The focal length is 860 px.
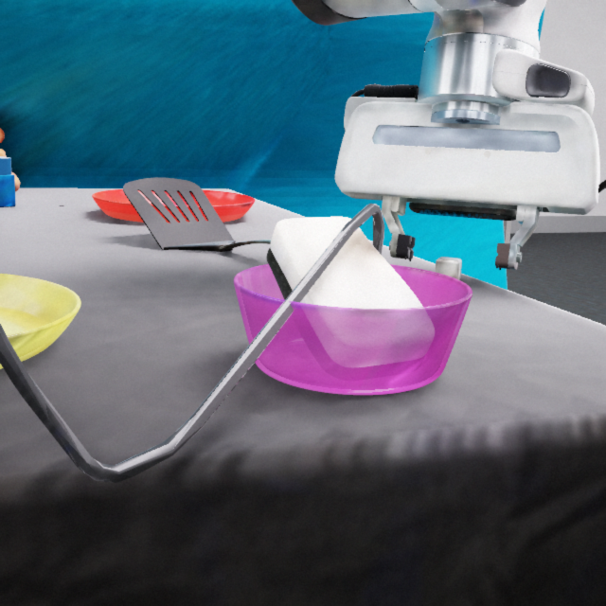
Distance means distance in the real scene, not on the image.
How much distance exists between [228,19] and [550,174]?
740 millimetres

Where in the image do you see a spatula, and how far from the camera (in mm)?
(184, 236), 786 mm

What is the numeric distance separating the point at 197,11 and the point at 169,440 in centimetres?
102.4

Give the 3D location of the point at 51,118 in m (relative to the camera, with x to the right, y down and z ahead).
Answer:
(-0.353, -0.259, 1.212)

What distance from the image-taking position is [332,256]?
1.357 feet

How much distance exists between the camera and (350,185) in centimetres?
68.3

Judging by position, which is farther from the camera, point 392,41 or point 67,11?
point 392,41

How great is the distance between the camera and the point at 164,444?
30.2 cm

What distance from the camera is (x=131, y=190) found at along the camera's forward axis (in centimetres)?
79.8

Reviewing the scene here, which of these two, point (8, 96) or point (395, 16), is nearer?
point (8, 96)

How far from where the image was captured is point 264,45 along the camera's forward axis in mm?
1268

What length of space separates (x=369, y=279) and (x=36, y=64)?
2.945 feet

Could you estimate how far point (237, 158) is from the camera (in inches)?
52.58

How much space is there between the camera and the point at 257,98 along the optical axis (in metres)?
1.302

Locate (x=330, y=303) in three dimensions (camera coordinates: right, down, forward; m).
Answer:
(0.013, 0.000, 0.407)

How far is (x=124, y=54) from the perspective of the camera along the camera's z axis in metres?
1.205

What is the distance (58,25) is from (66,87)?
0.277 feet

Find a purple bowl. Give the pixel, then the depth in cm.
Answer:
(392, 358), 38.3 cm

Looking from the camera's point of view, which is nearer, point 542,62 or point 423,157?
point 542,62
